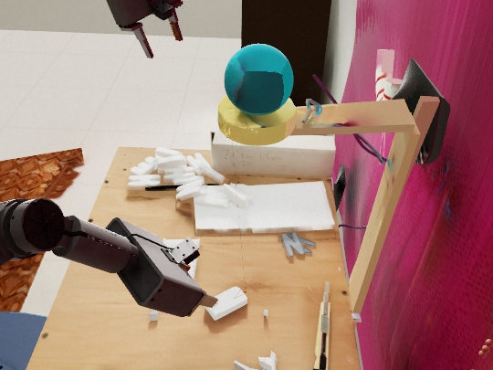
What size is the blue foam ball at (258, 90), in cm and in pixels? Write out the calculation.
True size ≈ 8.4 cm
Edges: (258, 43), (258, 116)
Apparent size = 116 − 43 = 73 px
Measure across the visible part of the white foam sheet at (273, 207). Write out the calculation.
True size ≈ 26.8 cm
Edges: (194, 210), (330, 205)
Apparent size = √((330 − 194)² + (210 − 205)²) = 136 px
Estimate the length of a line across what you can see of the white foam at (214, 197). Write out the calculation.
True size ≈ 5.8 cm
Edges: (198, 196), (227, 199)
Apparent size = √((227 − 198)² + (199 − 196)²) = 29 px
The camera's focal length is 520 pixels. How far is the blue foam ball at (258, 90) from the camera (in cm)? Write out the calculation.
Depth = focal length × true size ÷ apparent size = 520 × 8.4 ÷ 73 = 59.8 cm
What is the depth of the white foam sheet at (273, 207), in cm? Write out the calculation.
Depth = focal length × true size ÷ apparent size = 520 × 26.8 ÷ 136 = 102.5 cm
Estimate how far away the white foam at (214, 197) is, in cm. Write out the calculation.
Depth = focal length × true size ÷ apparent size = 520 × 5.8 ÷ 29 = 104.0 cm
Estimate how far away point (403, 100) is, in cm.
69.0
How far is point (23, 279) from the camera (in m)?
1.681
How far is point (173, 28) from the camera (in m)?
1.023
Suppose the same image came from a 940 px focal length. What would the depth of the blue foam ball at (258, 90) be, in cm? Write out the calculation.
Depth = focal length × true size ÷ apparent size = 940 × 8.4 ÷ 73 = 108.2 cm
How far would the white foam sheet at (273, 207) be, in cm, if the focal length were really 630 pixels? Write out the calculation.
Depth = focal length × true size ÷ apparent size = 630 × 26.8 ÷ 136 = 124.1 cm
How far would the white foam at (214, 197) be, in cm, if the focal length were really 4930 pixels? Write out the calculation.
Depth = focal length × true size ÷ apparent size = 4930 × 5.8 ÷ 29 = 986.0 cm
